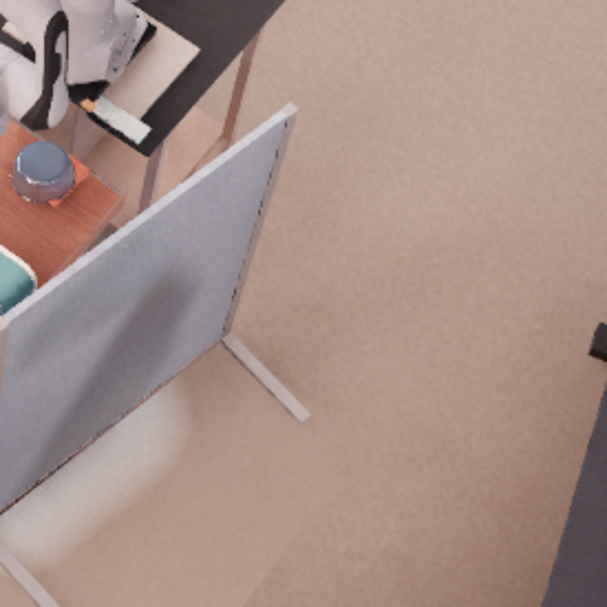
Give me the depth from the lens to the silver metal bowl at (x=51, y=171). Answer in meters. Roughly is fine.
4.0
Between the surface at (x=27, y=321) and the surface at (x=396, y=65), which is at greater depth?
surface at (x=396, y=65)
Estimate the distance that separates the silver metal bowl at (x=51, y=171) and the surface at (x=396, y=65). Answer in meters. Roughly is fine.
1.4
